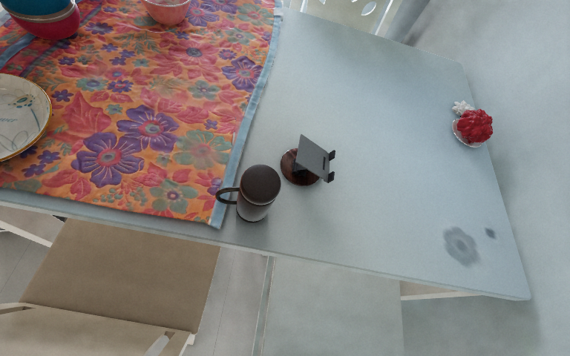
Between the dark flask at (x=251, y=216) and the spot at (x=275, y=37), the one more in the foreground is the dark flask at (x=251, y=216).
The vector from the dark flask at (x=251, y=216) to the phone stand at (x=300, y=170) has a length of 15.9 cm.
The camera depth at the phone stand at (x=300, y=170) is 57.0 cm.
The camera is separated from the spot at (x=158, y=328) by 61.2 cm.
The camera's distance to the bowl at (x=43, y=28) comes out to 54.0 cm.
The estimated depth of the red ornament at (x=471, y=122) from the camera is 72.9 cm.
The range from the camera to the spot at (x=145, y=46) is 64.0 cm.
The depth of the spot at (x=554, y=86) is 66.4 cm.
